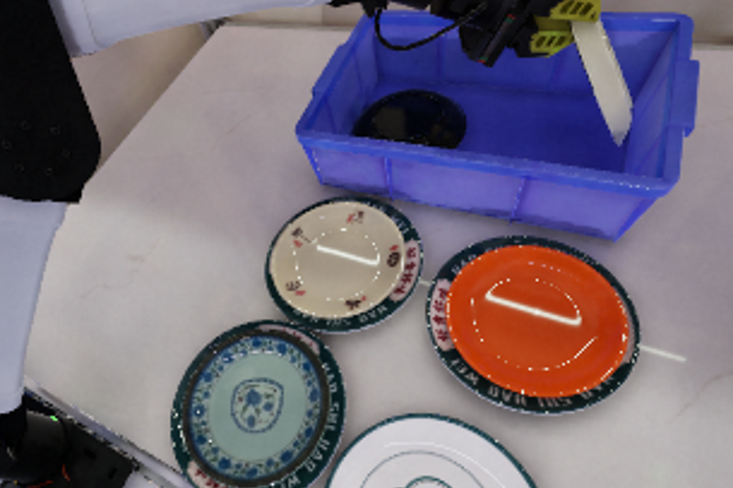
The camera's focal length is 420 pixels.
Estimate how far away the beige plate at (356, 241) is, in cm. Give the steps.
Actual size ≈ 15.2 cm
Opposite edges: (272, 260), (406, 260)
Size in the image = 406 - 272 = 134 px
Distance from the camera = focal length × actual size / size in the image = 420 × 15.2 / 134 = 47.6 cm
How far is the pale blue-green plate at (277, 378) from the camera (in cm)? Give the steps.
Actual size ≈ 15.0 cm
Opposite edges: (257, 329), (257, 487)
Size in the image = 487 - 329 = 158 px
Distance from the camera = focal length × actual size / size in the image = 420 × 15.0 / 158 = 39.9 cm
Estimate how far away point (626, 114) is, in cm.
38.4
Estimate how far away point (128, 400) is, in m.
0.47
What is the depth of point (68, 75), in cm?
20.8
